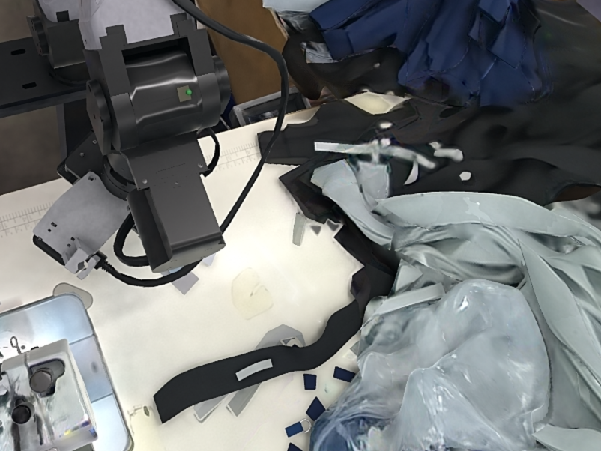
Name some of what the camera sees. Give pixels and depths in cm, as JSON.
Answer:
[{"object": "black strap", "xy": [189, 388], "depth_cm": 66.1}]

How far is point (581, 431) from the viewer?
61.1cm

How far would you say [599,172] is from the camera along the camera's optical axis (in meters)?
0.83

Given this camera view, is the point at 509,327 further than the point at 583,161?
No

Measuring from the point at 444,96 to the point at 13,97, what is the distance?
0.54 meters

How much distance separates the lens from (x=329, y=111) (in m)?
0.78

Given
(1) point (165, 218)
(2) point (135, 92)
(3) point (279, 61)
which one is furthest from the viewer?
(3) point (279, 61)

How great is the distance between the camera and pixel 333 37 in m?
0.78

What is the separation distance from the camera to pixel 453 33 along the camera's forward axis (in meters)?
0.82

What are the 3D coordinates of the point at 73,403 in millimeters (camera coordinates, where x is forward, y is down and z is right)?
(424, 124, -158)

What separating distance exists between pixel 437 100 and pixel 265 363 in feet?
1.36

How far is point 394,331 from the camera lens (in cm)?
73.8

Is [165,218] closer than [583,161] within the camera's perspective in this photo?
Yes

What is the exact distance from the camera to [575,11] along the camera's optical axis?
3.111 ft

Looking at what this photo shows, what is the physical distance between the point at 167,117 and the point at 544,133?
642 mm

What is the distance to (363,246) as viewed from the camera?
0.76 metres

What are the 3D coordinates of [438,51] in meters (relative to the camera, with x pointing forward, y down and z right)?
(0.820, -0.235, 0.185)

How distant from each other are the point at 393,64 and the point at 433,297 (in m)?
0.32
